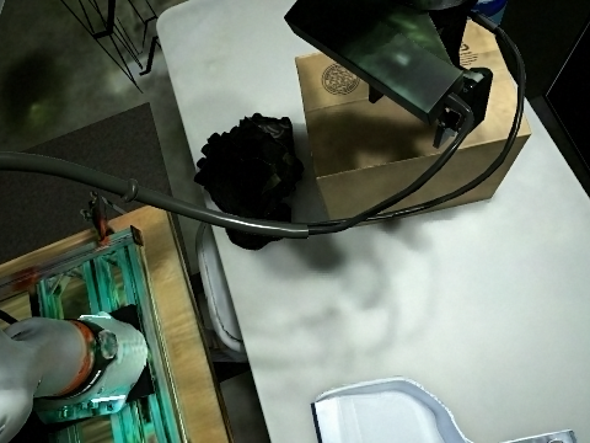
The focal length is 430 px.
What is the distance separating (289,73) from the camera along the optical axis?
2.819 ft

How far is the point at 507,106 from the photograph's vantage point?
0.527 m

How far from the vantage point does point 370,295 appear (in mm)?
693

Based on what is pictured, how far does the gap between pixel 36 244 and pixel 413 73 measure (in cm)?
194.4

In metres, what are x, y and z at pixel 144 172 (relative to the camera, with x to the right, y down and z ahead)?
(-0.630, -0.204, 1.867)

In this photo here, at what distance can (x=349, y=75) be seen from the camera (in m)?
0.582

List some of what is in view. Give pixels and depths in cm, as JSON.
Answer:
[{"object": "black glove", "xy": [250, 176], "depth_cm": 71.9}]

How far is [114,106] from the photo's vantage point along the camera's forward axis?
201.9 centimetres

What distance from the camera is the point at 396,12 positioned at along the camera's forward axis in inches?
12.13

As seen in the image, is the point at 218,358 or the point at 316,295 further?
the point at 218,358

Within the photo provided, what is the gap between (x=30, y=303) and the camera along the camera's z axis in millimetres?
913

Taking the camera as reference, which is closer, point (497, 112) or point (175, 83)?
point (497, 112)

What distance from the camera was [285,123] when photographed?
0.808m

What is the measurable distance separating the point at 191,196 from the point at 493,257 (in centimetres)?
135.6

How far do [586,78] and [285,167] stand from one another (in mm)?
1219

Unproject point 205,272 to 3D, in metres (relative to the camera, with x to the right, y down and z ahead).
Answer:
(-0.208, 0.119, 1.033)

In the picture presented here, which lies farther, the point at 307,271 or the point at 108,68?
the point at 108,68

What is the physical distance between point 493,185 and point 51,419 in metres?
0.859
